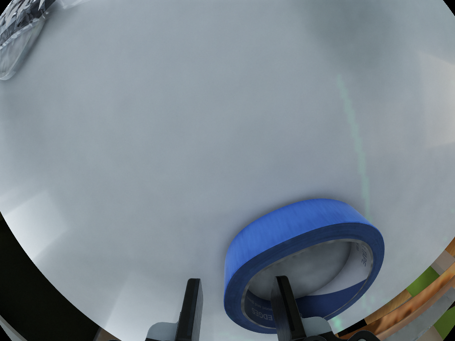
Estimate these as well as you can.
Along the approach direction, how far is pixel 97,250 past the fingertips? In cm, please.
1.4 centimeters

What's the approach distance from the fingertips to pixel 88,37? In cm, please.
1.4 centimeters

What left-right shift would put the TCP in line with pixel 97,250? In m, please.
0.096 meters to the left

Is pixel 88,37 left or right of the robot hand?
Left

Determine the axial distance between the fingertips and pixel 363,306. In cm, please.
1.3 centimeters

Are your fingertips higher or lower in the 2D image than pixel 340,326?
Higher

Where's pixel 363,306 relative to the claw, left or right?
Right

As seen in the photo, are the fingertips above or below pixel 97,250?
Below

